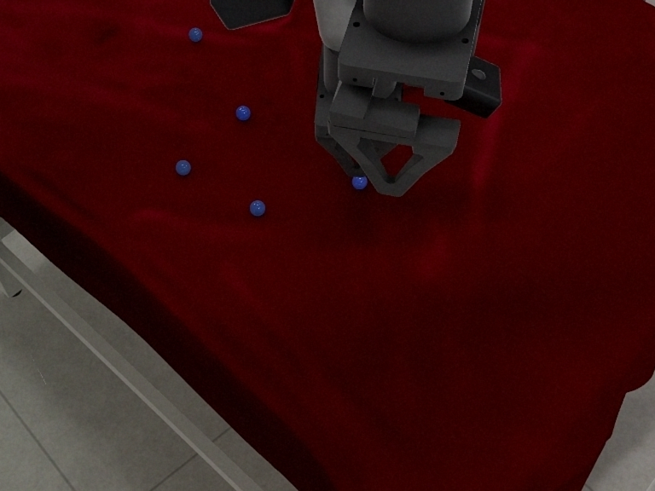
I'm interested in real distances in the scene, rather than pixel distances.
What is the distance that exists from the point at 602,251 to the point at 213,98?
38.9cm

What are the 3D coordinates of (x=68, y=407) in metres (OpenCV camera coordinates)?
(-0.427, 0.267, 1.507)

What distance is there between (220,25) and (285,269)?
312 mm

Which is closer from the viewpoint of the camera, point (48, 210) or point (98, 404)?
point (48, 210)

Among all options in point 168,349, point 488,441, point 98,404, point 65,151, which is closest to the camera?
point 488,441

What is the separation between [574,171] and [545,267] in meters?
0.111

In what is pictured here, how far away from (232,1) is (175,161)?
0.373 metres

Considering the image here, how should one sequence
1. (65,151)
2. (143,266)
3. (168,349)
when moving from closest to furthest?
(143,266)
(168,349)
(65,151)

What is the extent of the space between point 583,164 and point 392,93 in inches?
8.91

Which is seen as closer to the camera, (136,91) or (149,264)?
(149,264)

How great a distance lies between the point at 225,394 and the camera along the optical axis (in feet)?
2.420

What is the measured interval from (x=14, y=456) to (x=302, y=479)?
35.08 inches

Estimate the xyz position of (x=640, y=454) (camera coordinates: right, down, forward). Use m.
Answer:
(0.493, 0.330, 1.460)

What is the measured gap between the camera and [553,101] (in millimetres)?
884

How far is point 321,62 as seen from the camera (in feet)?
2.405

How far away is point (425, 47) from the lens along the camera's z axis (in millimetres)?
471

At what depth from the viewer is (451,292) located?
76.1 cm

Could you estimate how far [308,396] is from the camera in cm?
69.3

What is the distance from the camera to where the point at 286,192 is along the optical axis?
822 mm

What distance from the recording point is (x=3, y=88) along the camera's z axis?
0.899 m

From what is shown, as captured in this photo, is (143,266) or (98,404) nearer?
(143,266)

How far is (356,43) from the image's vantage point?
47.2 cm

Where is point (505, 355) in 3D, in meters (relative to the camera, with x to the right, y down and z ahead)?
(0.140, 0.087, 0.728)
